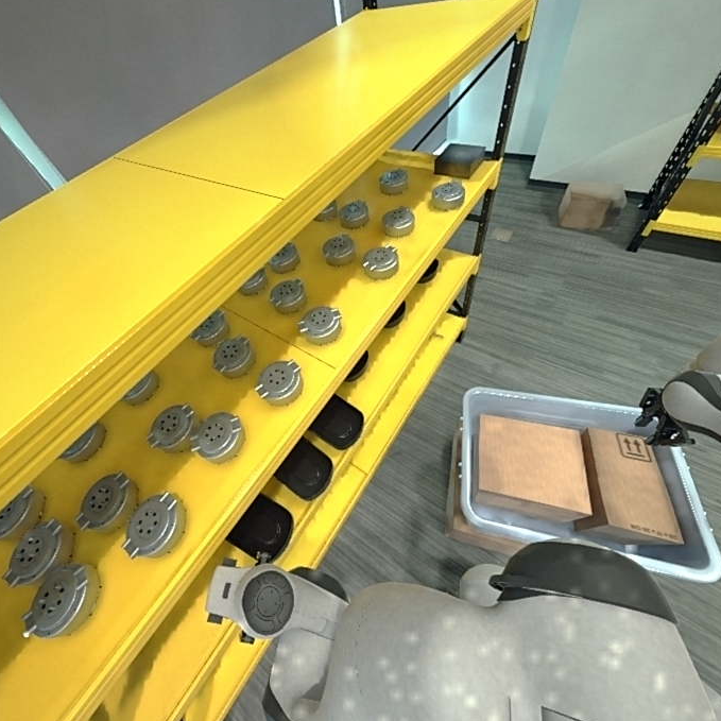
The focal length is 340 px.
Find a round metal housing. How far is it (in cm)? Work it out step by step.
Pixel: (224, 436)
Edges: (201, 423), (238, 452)
Apparent size = √((238 - 201)² + (452 - 423)²) = 47 px
Physical size ≈ 9.6 cm
Depth = focal length · physical size / apparent size = 340 · 9.6 / 47 = 69.4 cm
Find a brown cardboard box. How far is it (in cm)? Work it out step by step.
Pixel: (514, 455)
Edges: (526, 514), (541, 423)
Apparent size = √((541 - 526)² + (514 - 423)²) = 92 px
Physical size ≈ 31.3 cm
Depth = focal length · physical size / apparent size = 340 · 31.3 / 92 = 115.7 cm
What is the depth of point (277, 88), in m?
0.73
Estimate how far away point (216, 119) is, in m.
0.69
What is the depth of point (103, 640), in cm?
52.7
